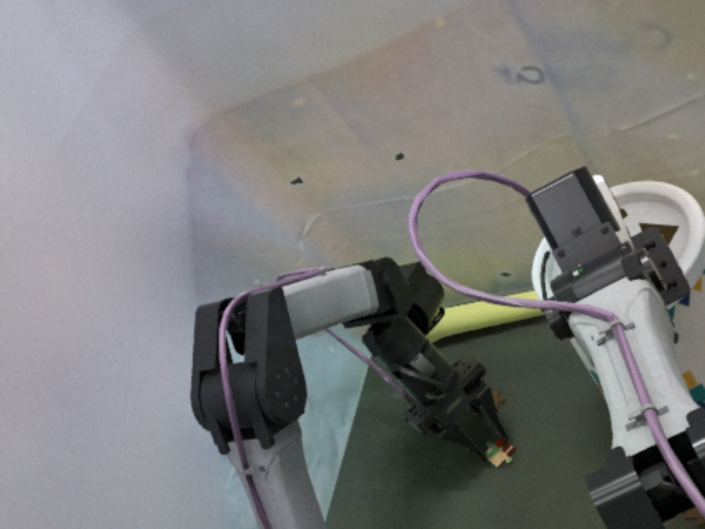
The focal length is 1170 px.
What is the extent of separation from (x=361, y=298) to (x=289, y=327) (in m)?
0.156

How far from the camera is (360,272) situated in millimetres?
1240

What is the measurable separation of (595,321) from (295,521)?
0.413 metres

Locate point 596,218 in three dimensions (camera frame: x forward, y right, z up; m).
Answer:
(0.912, 0.191, 0.036)

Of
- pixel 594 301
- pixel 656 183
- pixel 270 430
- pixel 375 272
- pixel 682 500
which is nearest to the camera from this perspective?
pixel 682 500

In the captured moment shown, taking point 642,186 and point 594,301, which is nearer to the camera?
point 594,301

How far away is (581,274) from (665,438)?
21.3cm

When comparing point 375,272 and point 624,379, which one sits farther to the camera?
point 375,272

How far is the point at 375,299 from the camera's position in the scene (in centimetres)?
125.1

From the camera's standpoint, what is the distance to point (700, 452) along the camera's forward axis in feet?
2.124

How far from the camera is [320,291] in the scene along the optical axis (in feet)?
3.882

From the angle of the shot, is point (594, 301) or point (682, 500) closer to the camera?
point (682, 500)

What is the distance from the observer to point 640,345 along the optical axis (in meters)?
0.755

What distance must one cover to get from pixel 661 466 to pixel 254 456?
19.35 inches

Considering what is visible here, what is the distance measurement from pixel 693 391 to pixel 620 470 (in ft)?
1.758

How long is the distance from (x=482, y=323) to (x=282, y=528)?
0.491 meters

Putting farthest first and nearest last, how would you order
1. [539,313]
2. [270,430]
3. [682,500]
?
1. [539,313]
2. [270,430]
3. [682,500]

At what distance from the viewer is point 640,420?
0.696 metres

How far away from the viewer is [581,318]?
81.4 centimetres

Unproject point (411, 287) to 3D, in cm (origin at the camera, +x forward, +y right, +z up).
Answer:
(133.5, 6.7, -2.6)

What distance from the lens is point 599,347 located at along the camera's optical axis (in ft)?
2.554

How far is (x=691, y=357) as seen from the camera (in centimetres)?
114.3

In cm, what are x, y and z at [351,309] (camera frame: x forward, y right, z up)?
(122.2, -0.1, -4.7)
